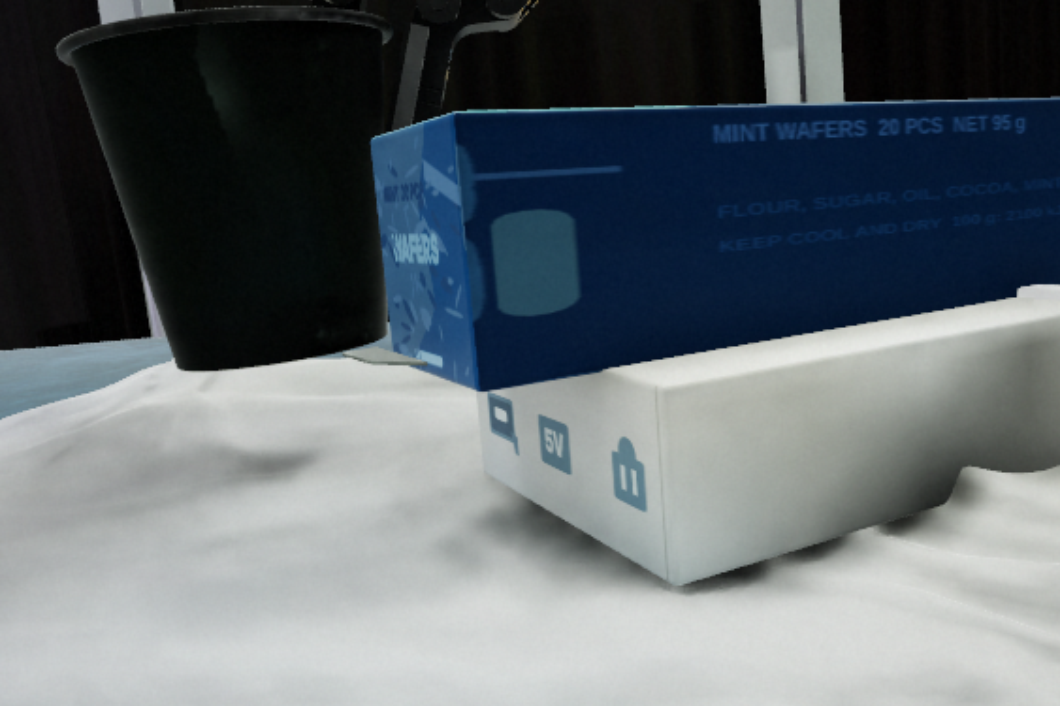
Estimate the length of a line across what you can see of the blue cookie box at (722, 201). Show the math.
Physical size ≈ 5.1 cm
Endpoints: (721, 105), (726, 347)
Size in pixels = √((726 − 721)² + (347 − 105)²) = 242 px
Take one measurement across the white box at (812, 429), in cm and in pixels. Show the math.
Physical size ≈ 4.4 cm
Endpoints: (794, 335), (833, 537)
Size in pixels = √((833 − 794)² + (537 − 335)²) = 206 px
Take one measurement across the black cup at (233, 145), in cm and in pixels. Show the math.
Physical size ≈ 9.3 cm
Endpoints: (222, 7), (252, 368)
Size in pixels = √((252 − 222)² + (368 − 7)²) = 362 px
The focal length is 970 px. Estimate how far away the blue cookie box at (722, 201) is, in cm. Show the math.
Distance = focal length × physical size / size in pixels = 970 × 5.1 / 242 = 20.4 cm
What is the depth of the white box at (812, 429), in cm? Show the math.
Distance = focal length × physical size / size in pixels = 970 × 4.4 / 206 = 20.7 cm
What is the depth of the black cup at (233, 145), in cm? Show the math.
Distance = focal length × physical size / size in pixels = 970 × 9.3 / 362 = 24.9 cm
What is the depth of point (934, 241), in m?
0.235
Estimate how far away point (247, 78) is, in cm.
24.4
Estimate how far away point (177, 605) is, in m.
0.193
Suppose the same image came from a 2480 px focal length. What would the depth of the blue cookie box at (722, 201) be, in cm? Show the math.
Distance = focal length × physical size / size in pixels = 2480 × 5.1 / 242 = 52.3 cm
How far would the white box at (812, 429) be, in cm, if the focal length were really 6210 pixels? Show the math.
Distance = focal length × physical size / size in pixels = 6210 × 4.4 / 206 = 132.6 cm
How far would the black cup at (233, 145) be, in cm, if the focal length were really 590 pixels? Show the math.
Distance = focal length × physical size / size in pixels = 590 × 9.3 / 362 = 15.2 cm
